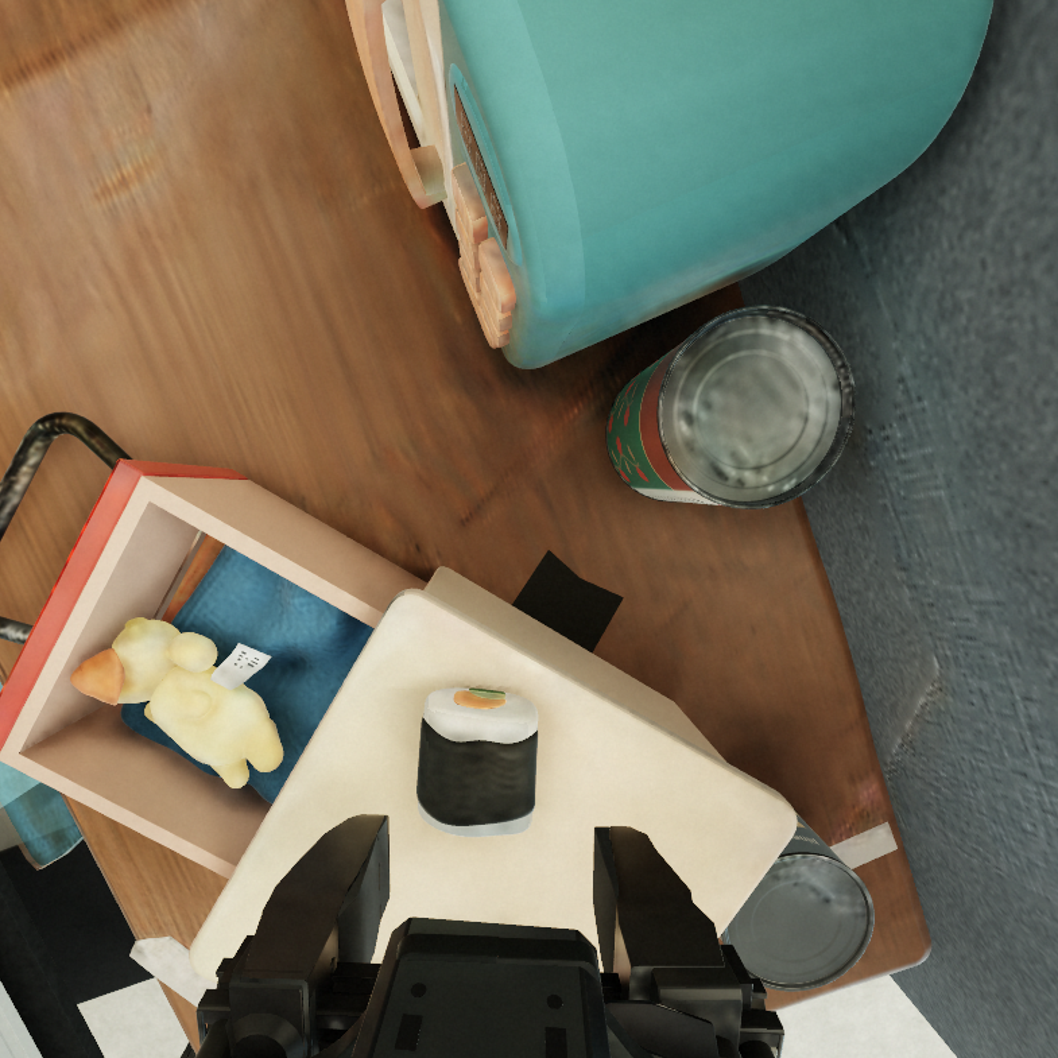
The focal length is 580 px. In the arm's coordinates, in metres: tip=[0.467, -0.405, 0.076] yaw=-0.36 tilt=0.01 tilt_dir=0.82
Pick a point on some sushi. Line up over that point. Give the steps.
Sushi: at (456, 728)
Going straight down, the gripper lands at: (489, 792)
Offset right in the image: about -0.009 m
Offset up in the image: about 0.032 m
Image right, in the arm's axes = (cos(yaw), sin(yaw)) = (cos(-0.36), sin(-0.36)) = (0.936, -0.352)
Image up, in the arm's axes = (-sin(yaw), cos(yaw)) = (0.352, 0.936)
Move = offset right * image right + offset up * image up = -0.009 * (0.936, -0.352) + 0.032 * (0.352, 0.936) = (0.003, 0.033) m
Goal = tip + move = (0.467, -0.405) + (0.003, 0.033) = (0.470, -0.372) m
Length of the move = sqrt(0.003^2 + 0.033^2) = 0.033 m
Lined up before moving (within 0.02 m)? 0.033 >= 0.02, so no
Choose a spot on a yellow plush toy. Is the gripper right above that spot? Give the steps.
Yellow plush toy: at (228, 725)
Going straight down, the gripper lands at: (489, 792)
Offset right in the image: about -0.090 m
Offset up in the image: about 0.013 m
Image right, in the arm's axes = (cos(yaw), sin(yaw)) = (cos(-0.36), sin(-0.36)) = (0.936, -0.352)
Image up, in the arm's axes = (-sin(yaw), cos(yaw)) = (0.352, 0.936)
Move = offset right * image right + offset up * image up = -0.090 * (0.936, -0.352) + 0.013 * (0.352, 0.936) = (-0.080, 0.044) m
Goal = tip + move = (0.467, -0.405) + (-0.080, 0.044) = (0.387, -0.361) m
Length of the move = sqrt((-0.080)^2 + 0.044^2) = 0.091 m
Lined up (within 0.02 m)? 0.091 >= 0.02, so no
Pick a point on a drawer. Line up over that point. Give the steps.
Drawer: at (134, 782)
Going straight down, the gripper lands at: (489, 792)
Offset right in the image: about -0.131 m
Offset up in the image: about -0.013 m
Image right, in the arm's axes = (cos(yaw), sin(yaw)) = (cos(-0.36), sin(-0.36)) = (0.936, -0.352)
Image up, in the arm's axes = (-sin(yaw), cos(yaw)) = (0.352, 0.936)
Move = offset right * image right + offset up * image up = -0.131 * (0.936, -0.352) + (-0.013) * (0.352, 0.936) = (-0.127, 0.034) m
Goal = tip + move = (0.467, -0.405) + (-0.127, 0.034) = (0.340, -0.371) m
Length of the move = sqrt((-0.127)^2 + 0.034^2) = 0.131 m
Lined up before moving (within 0.02 m)? 0.131 >= 0.02, so no
